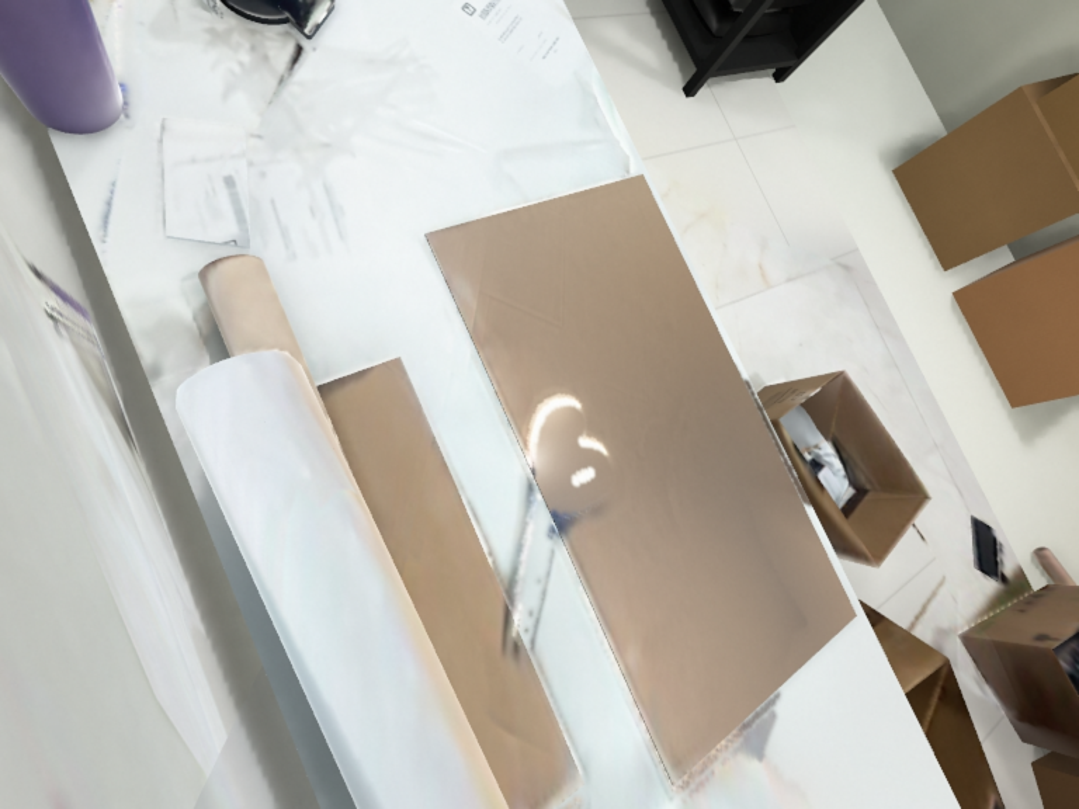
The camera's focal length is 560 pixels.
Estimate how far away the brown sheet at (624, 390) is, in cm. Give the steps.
Actual size ≈ 55.3 cm
Opposite edges: (540, 202), (764, 700)
Size in the image = √((764 - 540)² + (700 - 202)²) = 546 px
Depth = focal length · actual size / size in the image = 560 · 55.3 / 546 = 56.7 cm
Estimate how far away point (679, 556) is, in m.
0.550
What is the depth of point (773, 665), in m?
0.560
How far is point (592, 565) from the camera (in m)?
0.515
